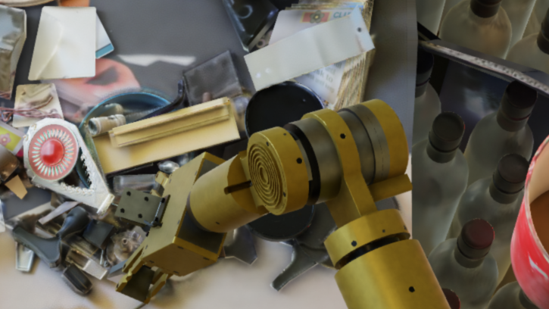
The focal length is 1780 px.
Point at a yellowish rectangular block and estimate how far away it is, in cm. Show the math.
Pixel: (203, 120)
Endpoints: (98, 155), (234, 117)
Span in pixels = sqrt((234 - 98)^2 + (155 - 117)^2) = 141 px
Physical span: about 13.4 cm
Distance from the camera = focal length * physical span / span in pixels = 1780 * 13.4 / 141 = 169.2 cm
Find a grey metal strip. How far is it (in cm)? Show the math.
Pixel: (297, 45)
Endpoints: (249, 73), (366, 26)
Span in pixels = sqrt((366 - 249)^2 + (73 - 26)^2) = 126 px
Physical span: about 11.8 cm
Distance from the camera = focal length * physical span / span in pixels = 1780 * 11.8 / 126 = 166.7 cm
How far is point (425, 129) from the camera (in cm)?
187.0
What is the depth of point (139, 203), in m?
1.52
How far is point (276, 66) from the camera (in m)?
1.69
